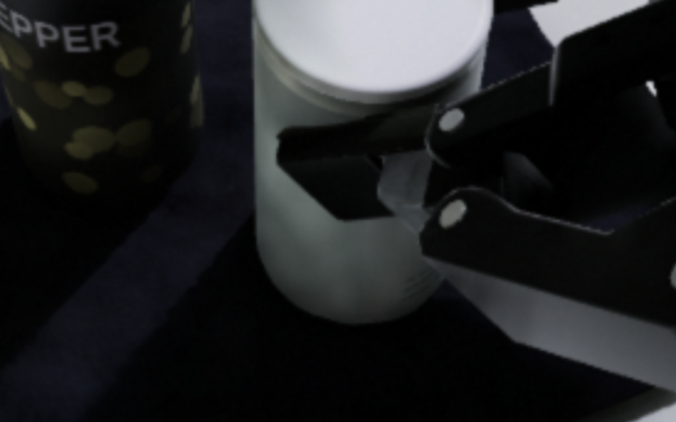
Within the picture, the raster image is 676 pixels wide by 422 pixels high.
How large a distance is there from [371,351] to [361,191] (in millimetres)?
67

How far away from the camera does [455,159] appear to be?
318 mm

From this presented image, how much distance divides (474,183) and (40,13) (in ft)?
0.305

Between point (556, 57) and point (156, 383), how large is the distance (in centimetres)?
13.2

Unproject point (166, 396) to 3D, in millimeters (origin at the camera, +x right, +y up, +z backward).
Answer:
(-35, -38, -401)

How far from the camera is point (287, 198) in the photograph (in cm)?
37.6

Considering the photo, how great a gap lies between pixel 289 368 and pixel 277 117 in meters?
0.071

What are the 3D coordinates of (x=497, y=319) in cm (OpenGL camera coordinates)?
(2.5, -1.7, -31.6)

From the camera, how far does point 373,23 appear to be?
0.340m

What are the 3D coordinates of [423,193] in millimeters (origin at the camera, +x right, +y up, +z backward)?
(14, 3, -323)

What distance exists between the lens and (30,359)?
405 mm

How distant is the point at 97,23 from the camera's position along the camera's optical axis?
36.1cm

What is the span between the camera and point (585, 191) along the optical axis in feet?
1.052

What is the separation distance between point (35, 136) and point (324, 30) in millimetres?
91

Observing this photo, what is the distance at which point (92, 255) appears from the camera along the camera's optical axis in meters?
0.416

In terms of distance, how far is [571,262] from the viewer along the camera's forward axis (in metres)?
0.286

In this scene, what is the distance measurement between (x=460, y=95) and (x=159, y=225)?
9.8cm

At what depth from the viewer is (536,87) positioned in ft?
1.023
